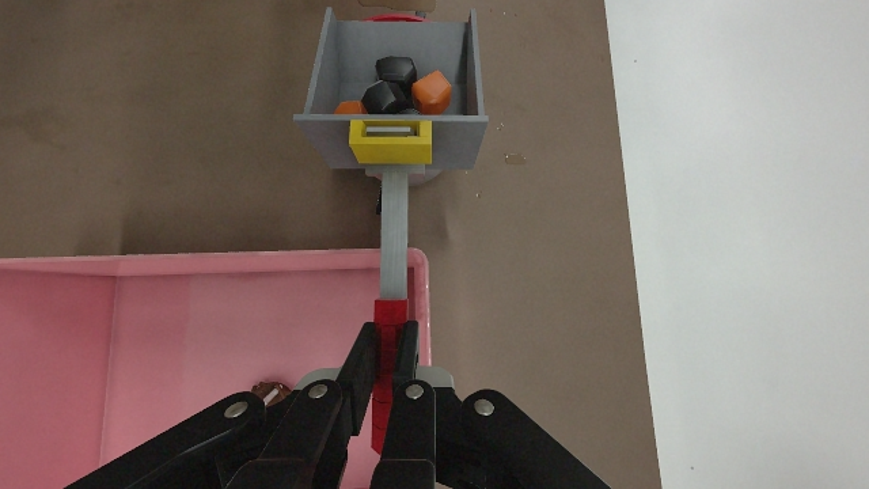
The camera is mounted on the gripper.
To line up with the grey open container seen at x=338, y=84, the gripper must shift left.
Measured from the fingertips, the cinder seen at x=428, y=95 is 5.0 inches away.
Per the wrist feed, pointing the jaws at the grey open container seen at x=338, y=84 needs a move up.
